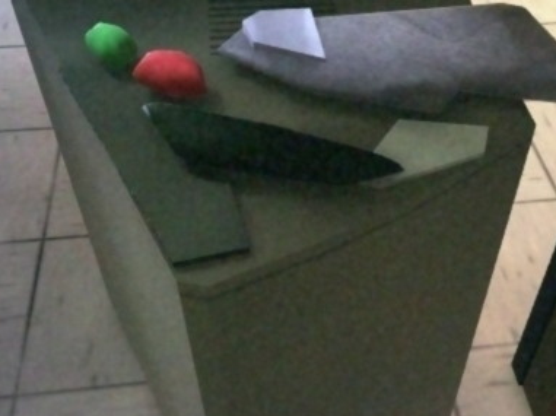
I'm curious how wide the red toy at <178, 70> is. 0.03 m
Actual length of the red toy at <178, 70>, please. 0.05 m
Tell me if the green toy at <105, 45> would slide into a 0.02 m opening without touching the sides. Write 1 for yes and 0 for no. 0
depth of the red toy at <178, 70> 0.50 m
